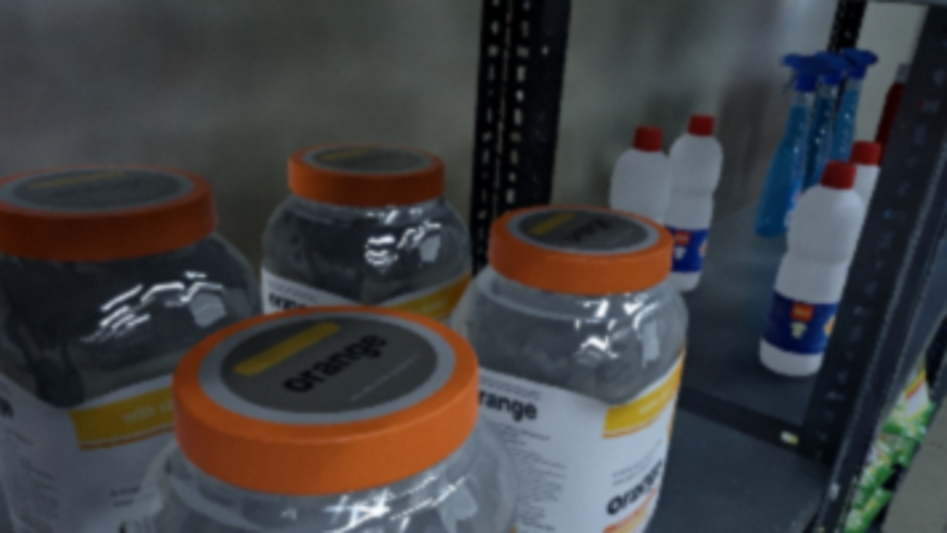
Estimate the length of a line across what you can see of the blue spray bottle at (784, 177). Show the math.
Actual span ≈ 21.9 cm
Edge pixels: (770, 236), (805, 93)
Span in pixels = √((805 - 770)² + (236 - 93)²) = 147 px
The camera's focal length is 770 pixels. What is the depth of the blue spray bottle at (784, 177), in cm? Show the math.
Depth = focal length · actual span / span in pixels = 770 · 21.9 / 147 = 114.7 cm
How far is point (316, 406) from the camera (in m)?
0.24
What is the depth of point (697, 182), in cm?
93.0
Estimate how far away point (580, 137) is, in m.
1.55
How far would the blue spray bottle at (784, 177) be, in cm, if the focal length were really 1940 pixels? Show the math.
Depth = focal length · actual span / span in pixels = 1940 · 21.9 / 147 = 289.0 cm
